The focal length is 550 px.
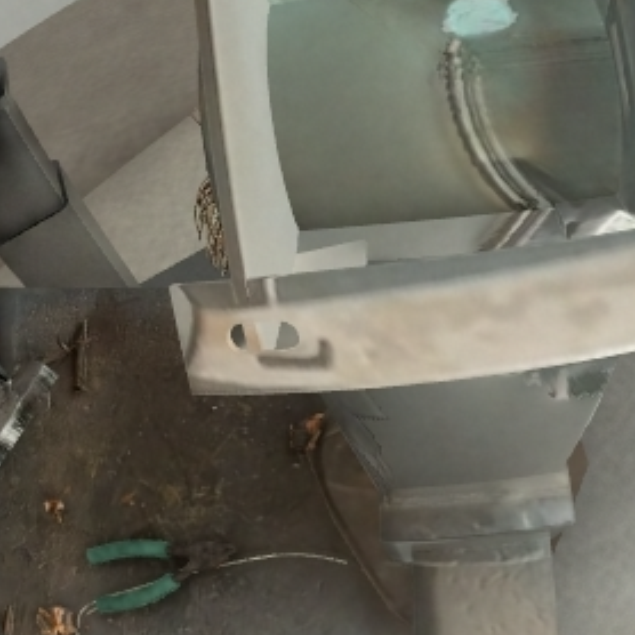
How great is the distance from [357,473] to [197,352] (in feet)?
0.72

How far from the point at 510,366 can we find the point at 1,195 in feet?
2.32

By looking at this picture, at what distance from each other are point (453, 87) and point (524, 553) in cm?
21.9

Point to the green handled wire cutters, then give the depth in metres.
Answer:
(209, 560), 0.370 metres

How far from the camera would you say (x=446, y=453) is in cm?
24.4

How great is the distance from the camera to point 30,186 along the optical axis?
663 millimetres

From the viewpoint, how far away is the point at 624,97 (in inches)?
7.25

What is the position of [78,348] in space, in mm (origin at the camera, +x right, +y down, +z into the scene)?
(-227, 38, 494)

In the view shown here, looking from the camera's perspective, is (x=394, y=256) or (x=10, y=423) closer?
(x=394, y=256)

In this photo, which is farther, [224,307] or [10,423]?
[10,423]

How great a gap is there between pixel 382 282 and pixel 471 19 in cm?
12.4

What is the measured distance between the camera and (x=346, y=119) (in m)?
0.21

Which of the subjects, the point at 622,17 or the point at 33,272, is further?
the point at 33,272

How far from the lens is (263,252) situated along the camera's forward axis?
0.640ft

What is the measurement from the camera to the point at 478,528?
0.770ft

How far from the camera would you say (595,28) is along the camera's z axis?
185 mm

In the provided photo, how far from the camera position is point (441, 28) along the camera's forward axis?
19.9cm

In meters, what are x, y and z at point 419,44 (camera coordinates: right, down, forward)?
(0.042, -0.110, 0.200)

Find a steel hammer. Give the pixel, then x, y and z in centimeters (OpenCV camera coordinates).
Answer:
[7, 419], at (-25.1, 9.6, 40.0)

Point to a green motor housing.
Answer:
(288, 133)
